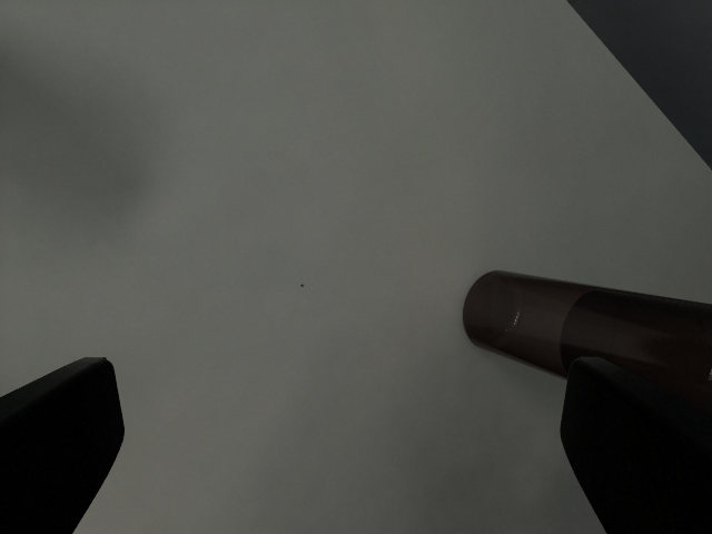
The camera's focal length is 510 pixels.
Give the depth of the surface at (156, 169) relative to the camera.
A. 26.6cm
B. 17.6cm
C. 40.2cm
A
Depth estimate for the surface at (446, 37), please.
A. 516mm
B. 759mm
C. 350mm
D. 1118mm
C
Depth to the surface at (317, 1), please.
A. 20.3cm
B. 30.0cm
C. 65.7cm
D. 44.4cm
B
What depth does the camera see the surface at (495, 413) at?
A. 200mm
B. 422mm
B
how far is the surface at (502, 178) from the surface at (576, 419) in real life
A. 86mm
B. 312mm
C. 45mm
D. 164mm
B
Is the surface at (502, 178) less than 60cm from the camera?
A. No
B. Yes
B
